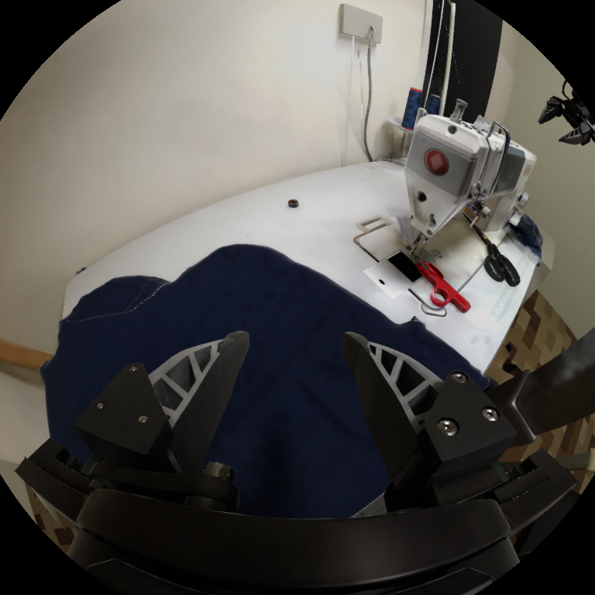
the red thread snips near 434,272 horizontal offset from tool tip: Right: 20.9 centimetres.
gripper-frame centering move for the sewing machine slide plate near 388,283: Right: 12.6 centimetres, down: 1.9 centimetres.
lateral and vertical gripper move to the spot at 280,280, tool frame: Left: 2.7 centimetres, down: 1.2 centimetres.
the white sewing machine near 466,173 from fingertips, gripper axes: Right: 18.1 centimetres, up: 13.2 centimetres, forward: 11.7 centimetres.
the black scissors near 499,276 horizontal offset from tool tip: Right: 36.3 centimetres.
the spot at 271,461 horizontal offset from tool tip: Left: 2.3 centimetres.
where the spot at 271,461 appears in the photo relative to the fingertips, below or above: Below.
